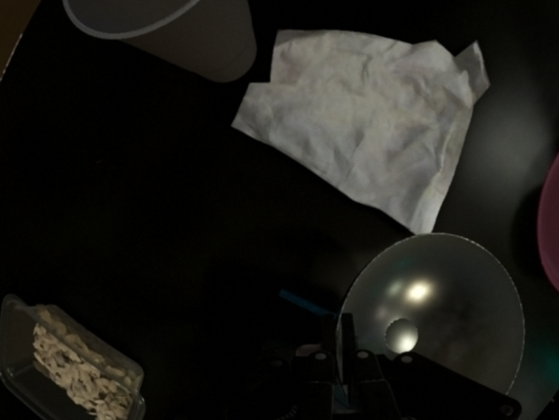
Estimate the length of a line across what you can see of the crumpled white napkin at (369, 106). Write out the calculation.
Actual size: about 18.4 cm
Endpoints: (271, 67), (463, 144)
Size in pixels = sqrt((463 - 271)^2 + (144 - 67)^2) = 207 px
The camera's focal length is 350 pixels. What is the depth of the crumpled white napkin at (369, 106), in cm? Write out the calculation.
Depth = focal length * actual size / size in pixels = 350 * 18.4 / 207 = 31.1 cm
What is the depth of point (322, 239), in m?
0.307
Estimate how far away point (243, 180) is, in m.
0.304
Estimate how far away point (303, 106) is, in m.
0.299
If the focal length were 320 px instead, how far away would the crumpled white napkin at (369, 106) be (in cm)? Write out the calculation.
Depth = focal length * actual size / size in pixels = 320 * 18.4 / 207 = 28.4 cm
